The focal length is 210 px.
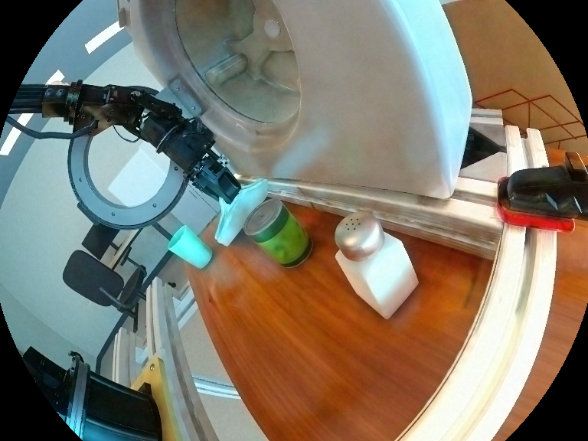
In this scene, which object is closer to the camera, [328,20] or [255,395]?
[328,20]

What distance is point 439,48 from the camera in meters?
0.073

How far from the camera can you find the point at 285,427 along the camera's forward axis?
10.0 centimetres

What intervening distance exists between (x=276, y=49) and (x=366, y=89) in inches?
8.50

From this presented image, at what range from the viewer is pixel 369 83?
3.45 inches

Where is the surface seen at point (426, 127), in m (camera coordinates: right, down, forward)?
(0.068, -0.048, 0.086)

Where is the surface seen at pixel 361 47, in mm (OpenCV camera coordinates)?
(32, -82, 72)

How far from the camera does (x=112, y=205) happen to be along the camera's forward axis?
0.269 meters

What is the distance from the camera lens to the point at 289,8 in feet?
0.232

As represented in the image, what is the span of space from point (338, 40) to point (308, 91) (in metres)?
0.047

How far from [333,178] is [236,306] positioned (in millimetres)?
173

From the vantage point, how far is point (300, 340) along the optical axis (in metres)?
0.151

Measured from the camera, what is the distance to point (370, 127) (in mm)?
113

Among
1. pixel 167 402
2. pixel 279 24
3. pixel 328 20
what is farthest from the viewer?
pixel 279 24

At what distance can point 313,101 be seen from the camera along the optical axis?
12.6 cm

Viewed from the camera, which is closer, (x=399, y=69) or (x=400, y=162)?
(x=399, y=69)

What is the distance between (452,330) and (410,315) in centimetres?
3.2
